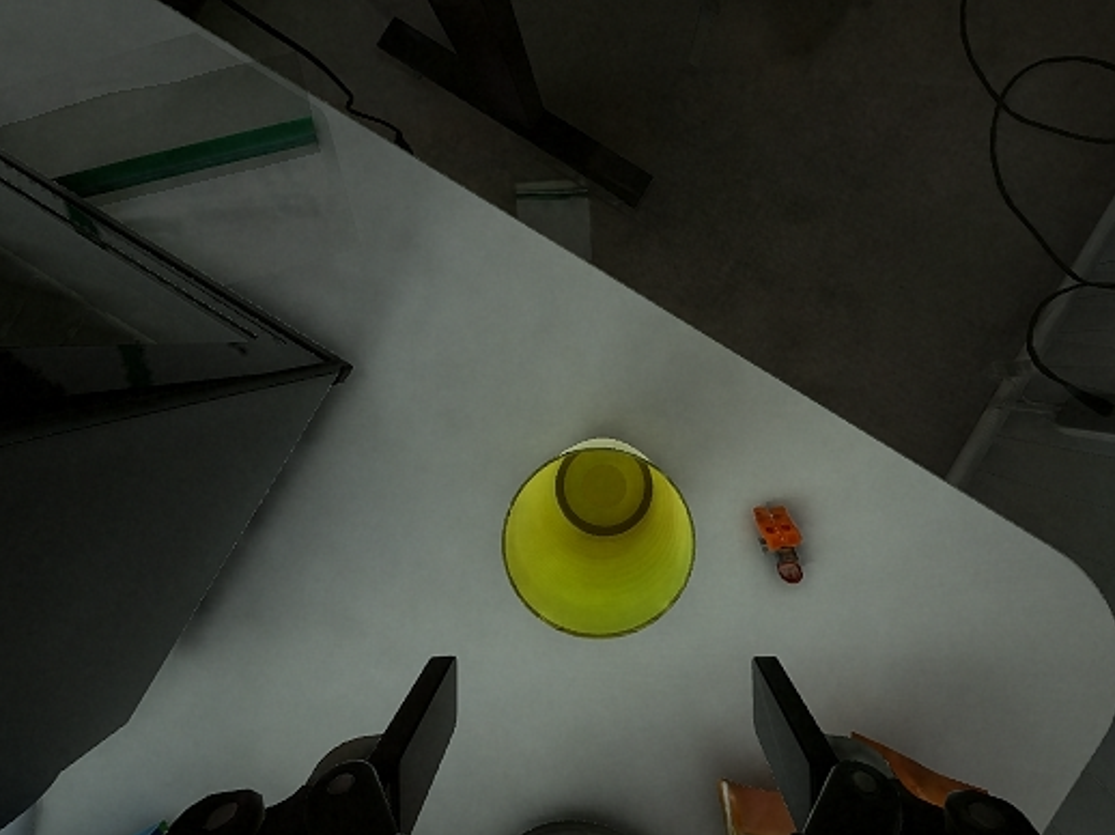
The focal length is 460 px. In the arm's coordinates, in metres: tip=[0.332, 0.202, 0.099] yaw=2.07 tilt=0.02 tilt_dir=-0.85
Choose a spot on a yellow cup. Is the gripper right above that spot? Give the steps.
Yellow cup: at (595, 564)
Where the gripper would land: (610, 526)
Gap right in the image ≈ -0.007 m
Gap up in the image ≈ -0.009 m
Image right, in the arm's axes = (cos(yaw), sin(yaw)) = (cos(2.07), sin(2.07)) = (-0.479, 0.878)
Image up, in the arm's axes = (-sin(yaw), cos(yaw)) = (-0.878, -0.479)
Move = gap right × image right + gap up × image up = -0.007 × (-0.479, 0.878) + (-0.009) × (-0.878, -0.479) = (0.011, -0.002) m
Target = tip + move = (0.332, 0.202) + (0.011, -0.002) = (0.343, 0.200) m
Distance to move = √(0.011² + (-0.002)²) = 0.011 m
Lined up (within 0.02 m)? 0.011 < 0.02, so yes
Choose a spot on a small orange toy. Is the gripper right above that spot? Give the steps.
Small orange toy: at (788, 567)
Where the gripper would land: (610, 526)
Gap right in the image ≈ 0.100 m
Gap up in the image ≈ -0.019 m
Image right, in the arm's axes = (cos(yaw), sin(yaw)) = (cos(2.07), sin(2.07)) = (-0.479, 0.878)
Image up, in the arm's axes = (-sin(yaw), cos(yaw)) = (-0.878, -0.479)
Move = gap right × image right + gap up × image up = 0.100 × (-0.479, 0.878) + (-0.019) × (-0.878, -0.479) = (-0.031, 0.097) m
Target = tip + move = (0.332, 0.202) + (-0.031, 0.097) = (0.301, 0.299) m
Distance to move = √((-0.031)² + 0.097²) = 0.102 m
Lined up (within 0.02 m)? 0.102 ≥ 0.02, so no
